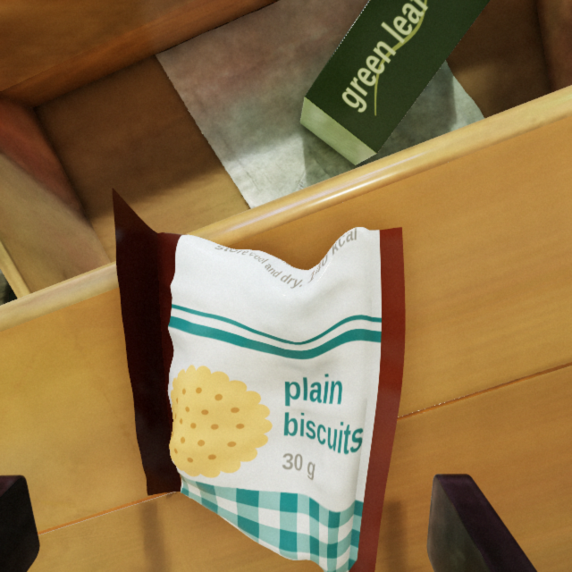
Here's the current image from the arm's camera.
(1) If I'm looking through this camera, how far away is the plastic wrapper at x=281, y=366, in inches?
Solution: 4
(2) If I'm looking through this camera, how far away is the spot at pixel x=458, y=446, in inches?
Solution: 5
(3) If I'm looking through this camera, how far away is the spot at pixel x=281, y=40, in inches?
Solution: 12
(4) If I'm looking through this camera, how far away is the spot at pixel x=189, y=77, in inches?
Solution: 12
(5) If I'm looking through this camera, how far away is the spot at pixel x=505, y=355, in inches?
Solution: 5
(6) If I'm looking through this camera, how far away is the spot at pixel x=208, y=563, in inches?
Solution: 5
